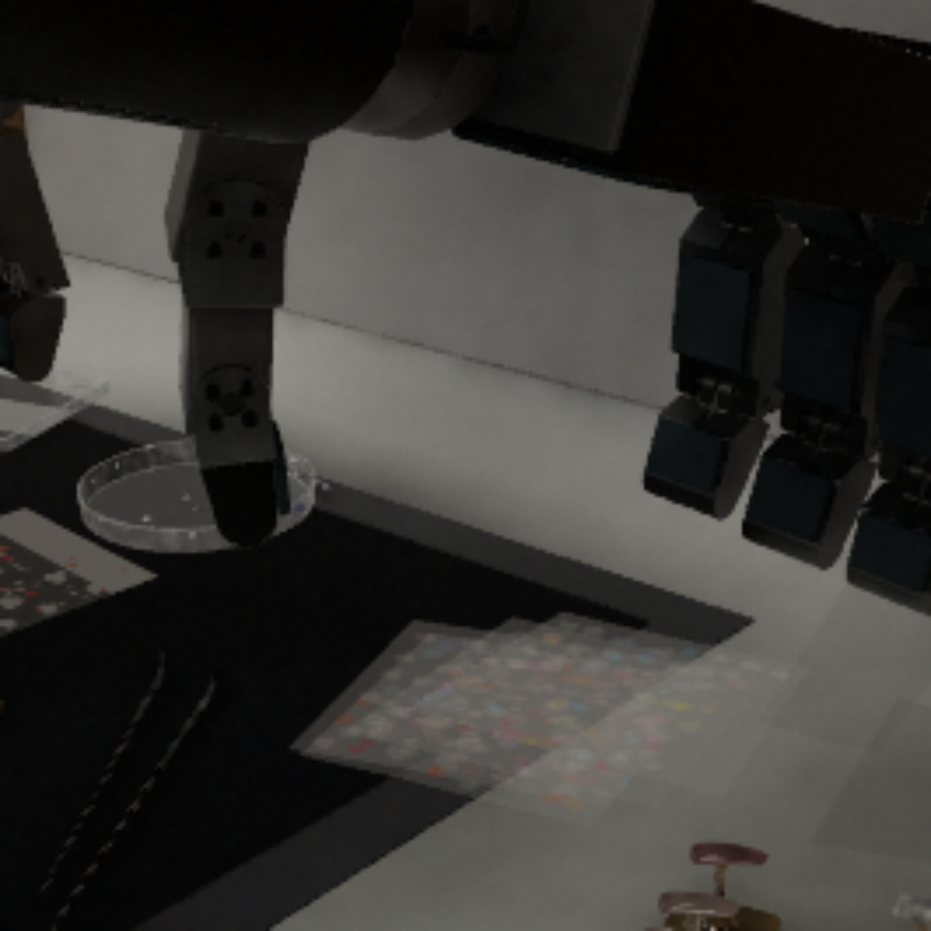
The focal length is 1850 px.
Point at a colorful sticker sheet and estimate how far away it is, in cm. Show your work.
Pixel: (456, 698)
Edges: (364, 670), (748, 757)
Apparent span = √((748 − 364)² + (757 − 670)²) = 394 px
Actual span ≈ 13.3 cm
Distance from the camera = focal length × actual span ÷ apparent span = 1850 × 13.3 ÷ 394 = 62.4 cm
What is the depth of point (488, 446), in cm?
83.7
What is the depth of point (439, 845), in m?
0.540
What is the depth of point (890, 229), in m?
0.443
